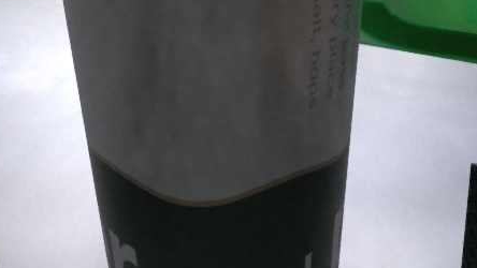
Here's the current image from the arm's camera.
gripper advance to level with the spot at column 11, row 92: 5.1 inches.
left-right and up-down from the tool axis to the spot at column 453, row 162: Right 3.0 inches, down 0.8 inches.
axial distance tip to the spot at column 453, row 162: 3.3 inches.
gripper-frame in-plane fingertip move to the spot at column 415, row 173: Right 2.4 inches, down 0.9 inches.
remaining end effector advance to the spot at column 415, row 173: 3.1 inches.
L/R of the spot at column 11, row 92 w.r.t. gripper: Left.
